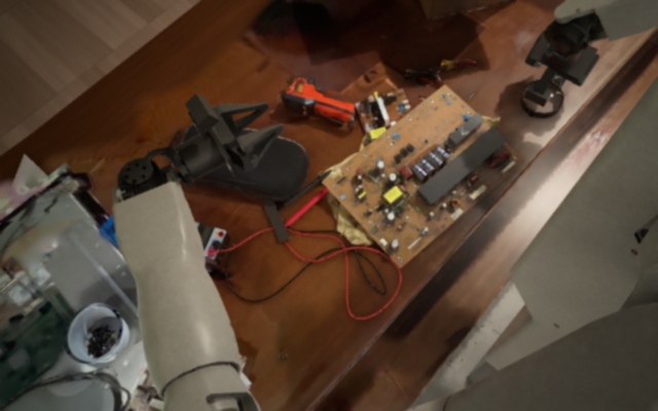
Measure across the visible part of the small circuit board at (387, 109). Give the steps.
Physical span ≈ 11.0 cm
Endpoints: (361, 123), (408, 100)
Span in pixels = √((408 - 361)² + (123 - 100)²) = 52 px
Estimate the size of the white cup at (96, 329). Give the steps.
Physical span ≈ 10.0 cm
Endpoints: (96, 303), (96, 362)
Span in pixels = 362 - 303 = 59 px
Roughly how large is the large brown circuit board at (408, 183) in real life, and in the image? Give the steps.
Physical span ≈ 32.3 cm
Endpoints: (361, 224), (484, 118)
Span in pixels = √((484 - 361)² + (224 - 118)²) = 162 px
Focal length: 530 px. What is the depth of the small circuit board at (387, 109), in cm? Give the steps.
Depth = focal length · physical span / span in pixels = 530 · 11.0 / 52 = 112.1 cm
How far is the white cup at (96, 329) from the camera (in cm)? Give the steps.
Depth = focal length · physical span / span in pixels = 530 · 10.0 / 59 = 89.8 cm
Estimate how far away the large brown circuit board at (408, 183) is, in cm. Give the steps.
Depth = focal length · physical span / span in pixels = 530 · 32.3 / 162 = 105.7 cm
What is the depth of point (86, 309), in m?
0.911
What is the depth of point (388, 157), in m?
1.040
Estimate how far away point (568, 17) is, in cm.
85.3
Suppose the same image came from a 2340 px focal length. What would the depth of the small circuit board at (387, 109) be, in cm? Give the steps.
Depth = focal length · physical span / span in pixels = 2340 · 11.0 / 52 = 495.0 cm
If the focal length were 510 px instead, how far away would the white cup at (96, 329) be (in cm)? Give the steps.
Depth = focal length · physical span / span in pixels = 510 · 10.0 / 59 = 86.4 cm
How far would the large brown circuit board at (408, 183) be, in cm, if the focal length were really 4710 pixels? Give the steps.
Depth = focal length · physical span / span in pixels = 4710 · 32.3 / 162 = 939.1 cm
